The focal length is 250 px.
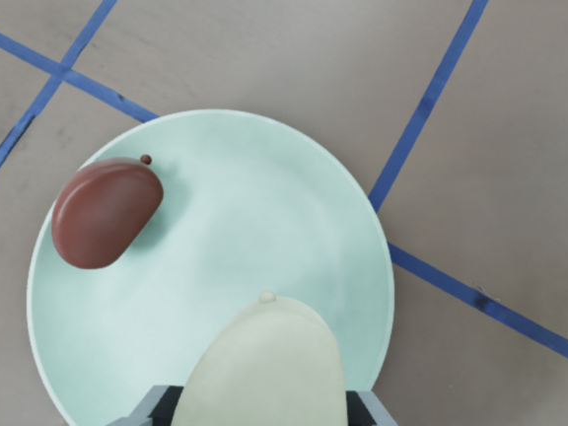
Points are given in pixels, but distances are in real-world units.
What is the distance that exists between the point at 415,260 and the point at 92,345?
204 millimetres

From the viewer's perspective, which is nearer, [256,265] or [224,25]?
[256,265]

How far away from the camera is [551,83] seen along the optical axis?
0.638ft

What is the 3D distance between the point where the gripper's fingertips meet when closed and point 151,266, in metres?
0.108

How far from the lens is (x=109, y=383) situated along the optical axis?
0.134m

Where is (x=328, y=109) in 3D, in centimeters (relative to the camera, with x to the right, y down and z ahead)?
(3.0, -7.2, 18.0)

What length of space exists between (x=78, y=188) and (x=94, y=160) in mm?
39

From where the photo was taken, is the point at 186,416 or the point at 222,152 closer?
the point at 186,416

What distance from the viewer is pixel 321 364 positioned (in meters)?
0.056

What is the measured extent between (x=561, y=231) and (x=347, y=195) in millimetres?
144

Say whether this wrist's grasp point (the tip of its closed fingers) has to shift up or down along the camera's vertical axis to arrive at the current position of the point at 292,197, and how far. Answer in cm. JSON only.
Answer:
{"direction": "up", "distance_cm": 7.1}

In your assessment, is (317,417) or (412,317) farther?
(412,317)

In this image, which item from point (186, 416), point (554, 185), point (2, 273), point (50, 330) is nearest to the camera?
point (186, 416)

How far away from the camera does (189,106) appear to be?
0.566 feet

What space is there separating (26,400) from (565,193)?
0.368 metres

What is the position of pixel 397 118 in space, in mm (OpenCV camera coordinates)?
(76, -65, 183)

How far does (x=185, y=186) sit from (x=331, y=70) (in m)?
0.131

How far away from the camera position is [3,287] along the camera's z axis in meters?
0.147

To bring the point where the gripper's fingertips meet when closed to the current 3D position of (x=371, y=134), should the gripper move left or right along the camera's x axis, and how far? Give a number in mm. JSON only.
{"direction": "right", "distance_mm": 65}

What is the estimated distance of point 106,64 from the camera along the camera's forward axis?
17.1 cm

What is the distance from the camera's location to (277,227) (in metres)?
0.159

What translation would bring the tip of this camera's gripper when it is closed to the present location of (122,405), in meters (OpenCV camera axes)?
(-0.083, 0.047, 0.054)

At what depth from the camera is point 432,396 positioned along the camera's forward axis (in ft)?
0.530

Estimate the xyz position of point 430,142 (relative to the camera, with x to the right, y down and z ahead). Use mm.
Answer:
(97, -48, 182)

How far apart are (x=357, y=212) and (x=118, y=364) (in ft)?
0.543

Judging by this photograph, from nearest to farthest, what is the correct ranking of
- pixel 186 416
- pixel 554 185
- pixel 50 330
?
pixel 186 416, pixel 50 330, pixel 554 185

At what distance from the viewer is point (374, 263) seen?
14.6cm
